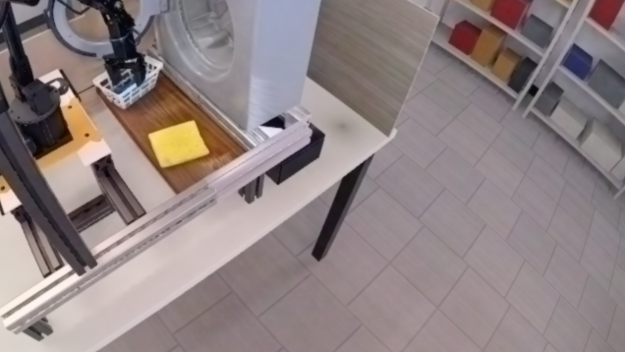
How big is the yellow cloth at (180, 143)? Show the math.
Physical size: about 10.4 cm
Edge pixels: (154, 152), (201, 136)
Size in pixels = sqrt((201 - 154)^2 + (152 - 136)^2) = 50 px
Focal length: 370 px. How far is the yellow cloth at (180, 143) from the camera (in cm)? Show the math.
Distance = focal length * physical size / size in pixels = 370 * 10.4 / 50 = 77.0 cm
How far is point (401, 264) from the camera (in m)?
1.591
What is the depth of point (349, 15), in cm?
85.6
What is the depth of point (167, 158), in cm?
73.6
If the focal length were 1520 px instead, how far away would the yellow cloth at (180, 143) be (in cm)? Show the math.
Distance = focal length * physical size / size in pixels = 1520 * 10.4 / 50 = 316.2 cm
